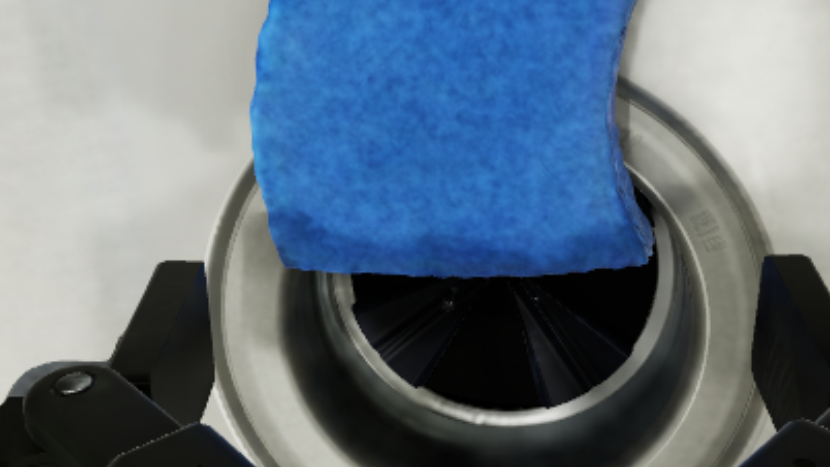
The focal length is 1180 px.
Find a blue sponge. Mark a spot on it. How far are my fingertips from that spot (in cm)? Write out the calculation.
Where the fingertips would meet: pixel (484, 274), depth ≈ 20.0 cm
Blue sponge: pixel (521, 1), depth ≈ 19.6 cm
Forward = object depth - fingertip depth = 19.6 - 20.0 = -0.4 cm
Right of the fingertips ≈ 0.6 cm
Down from the fingertips ≈ -4.6 cm
Total distance = √(forward² + right² + down²) = √((-0.4)² + 0.6² + (-4.6)²) = 4.7 cm
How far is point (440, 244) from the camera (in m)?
0.22
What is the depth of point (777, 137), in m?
0.23
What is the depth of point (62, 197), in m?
0.24
